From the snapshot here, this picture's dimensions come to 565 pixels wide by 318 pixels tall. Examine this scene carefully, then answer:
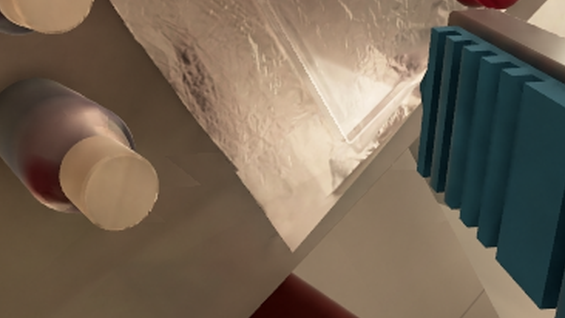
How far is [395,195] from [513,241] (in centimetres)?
156.1

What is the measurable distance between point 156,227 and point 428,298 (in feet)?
5.049

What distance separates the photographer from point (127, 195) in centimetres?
20.5

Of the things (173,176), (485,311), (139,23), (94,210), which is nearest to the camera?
(94,210)

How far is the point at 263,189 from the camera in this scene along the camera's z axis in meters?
0.372

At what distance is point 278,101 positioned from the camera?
0.363m

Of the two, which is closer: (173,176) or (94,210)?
(94,210)

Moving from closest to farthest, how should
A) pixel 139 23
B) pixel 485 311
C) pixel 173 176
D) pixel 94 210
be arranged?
1. pixel 94 210
2. pixel 139 23
3. pixel 173 176
4. pixel 485 311

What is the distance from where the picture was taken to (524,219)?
69mm

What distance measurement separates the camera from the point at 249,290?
0.387 meters

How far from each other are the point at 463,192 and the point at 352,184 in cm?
33.6

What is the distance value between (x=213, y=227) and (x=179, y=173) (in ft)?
0.133

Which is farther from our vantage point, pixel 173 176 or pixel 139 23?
pixel 173 176

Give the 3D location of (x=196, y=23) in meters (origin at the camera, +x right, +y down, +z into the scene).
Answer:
(-0.043, -0.068, 0.319)

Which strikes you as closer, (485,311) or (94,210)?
(94,210)

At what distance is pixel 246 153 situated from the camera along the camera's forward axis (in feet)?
1.177

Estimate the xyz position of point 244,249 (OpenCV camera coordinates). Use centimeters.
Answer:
(-2.3, 5.1, 37.7)

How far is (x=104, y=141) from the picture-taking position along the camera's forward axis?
0.211 m

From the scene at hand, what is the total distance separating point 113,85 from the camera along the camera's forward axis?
301 millimetres

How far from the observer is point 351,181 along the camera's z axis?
412 millimetres

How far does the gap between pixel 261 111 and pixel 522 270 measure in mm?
292

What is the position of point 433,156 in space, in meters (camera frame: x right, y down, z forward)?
(0.019, -0.001, 0.087)

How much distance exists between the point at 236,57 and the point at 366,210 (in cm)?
125.7
